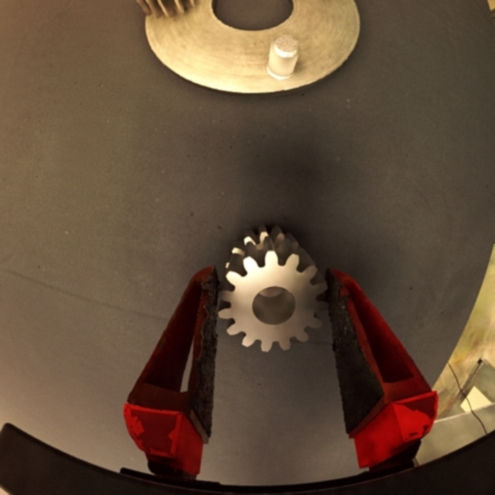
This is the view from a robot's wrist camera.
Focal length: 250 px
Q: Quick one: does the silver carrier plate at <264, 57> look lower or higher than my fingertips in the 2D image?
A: higher
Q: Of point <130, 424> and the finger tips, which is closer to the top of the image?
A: the finger tips
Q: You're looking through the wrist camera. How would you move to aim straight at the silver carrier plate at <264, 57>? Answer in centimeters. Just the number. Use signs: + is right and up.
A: (-0.2, +9.7)
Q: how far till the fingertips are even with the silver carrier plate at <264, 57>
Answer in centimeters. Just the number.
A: 7.2
